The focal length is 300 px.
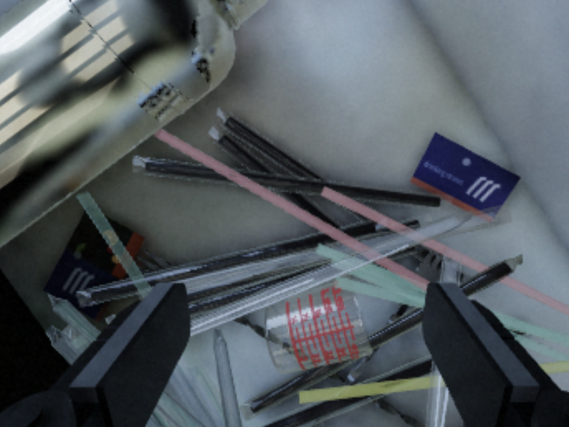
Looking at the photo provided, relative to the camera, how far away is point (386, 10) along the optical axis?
0.173m

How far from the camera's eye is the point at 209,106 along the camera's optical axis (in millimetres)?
187

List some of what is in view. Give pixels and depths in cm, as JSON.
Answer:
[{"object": "clear straw", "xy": [305, 282], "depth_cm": 16.4}, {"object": "silver cocktail shaker", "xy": [73, 121], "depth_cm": 13.1}, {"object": "black straw", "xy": [250, 159], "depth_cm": 18.1}, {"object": "clear measuring glass", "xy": [288, 326], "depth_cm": 15.8}]

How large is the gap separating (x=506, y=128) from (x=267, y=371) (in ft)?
0.702

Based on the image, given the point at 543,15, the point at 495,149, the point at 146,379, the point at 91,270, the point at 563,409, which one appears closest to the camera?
the point at 563,409

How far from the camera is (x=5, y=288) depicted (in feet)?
0.670

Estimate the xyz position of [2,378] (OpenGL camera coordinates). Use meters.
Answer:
(-0.147, -0.086, -0.178)

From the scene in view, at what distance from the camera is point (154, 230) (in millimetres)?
198

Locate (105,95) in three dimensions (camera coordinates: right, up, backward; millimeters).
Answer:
(-74, 51, -129)

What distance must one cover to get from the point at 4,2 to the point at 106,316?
7.37 inches

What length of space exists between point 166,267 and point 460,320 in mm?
170

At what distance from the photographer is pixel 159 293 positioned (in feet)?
0.290

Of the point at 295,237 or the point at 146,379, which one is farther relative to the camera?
the point at 295,237

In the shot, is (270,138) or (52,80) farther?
(270,138)

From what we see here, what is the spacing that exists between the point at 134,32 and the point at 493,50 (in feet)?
0.557

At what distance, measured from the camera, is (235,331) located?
7.91 inches

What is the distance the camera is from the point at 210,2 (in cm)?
12.8

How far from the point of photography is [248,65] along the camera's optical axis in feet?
0.600
